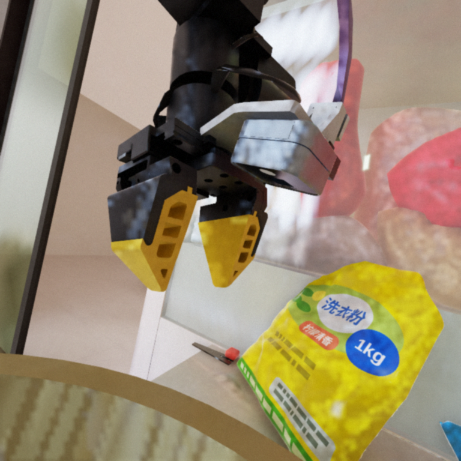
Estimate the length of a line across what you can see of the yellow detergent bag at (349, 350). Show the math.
True span ≈ 19.5 cm
Edge pixels: (278, 433), (417, 272)
Apparent span = √((417 - 278)² + (433 - 272)²) = 213 px
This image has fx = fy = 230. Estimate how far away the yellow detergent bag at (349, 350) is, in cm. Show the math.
Depth = focal length × true span / apparent span = 230 × 19.5 / 213 = 21.1 cm
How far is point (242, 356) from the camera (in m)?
0.287
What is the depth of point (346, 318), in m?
0.226
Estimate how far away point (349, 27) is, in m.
0.117
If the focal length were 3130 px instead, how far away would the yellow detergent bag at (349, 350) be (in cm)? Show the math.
Depth = focal length × true span / apparent span = 3130 × 19.5 / 213 = 286.5 cm
